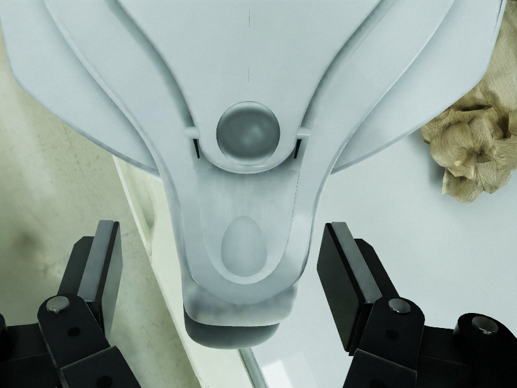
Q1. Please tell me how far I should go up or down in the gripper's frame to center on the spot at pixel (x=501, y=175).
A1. down: 5.0 cm

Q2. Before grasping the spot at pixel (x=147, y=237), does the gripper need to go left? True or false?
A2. true

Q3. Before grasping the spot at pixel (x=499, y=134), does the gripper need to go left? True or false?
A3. false

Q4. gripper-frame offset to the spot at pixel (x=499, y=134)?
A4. right: 20.6 cm, down: 2.3 cm, forward: 16.0 cm

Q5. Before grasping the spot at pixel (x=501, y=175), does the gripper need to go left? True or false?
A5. false

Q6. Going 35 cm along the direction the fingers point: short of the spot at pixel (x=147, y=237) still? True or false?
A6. false

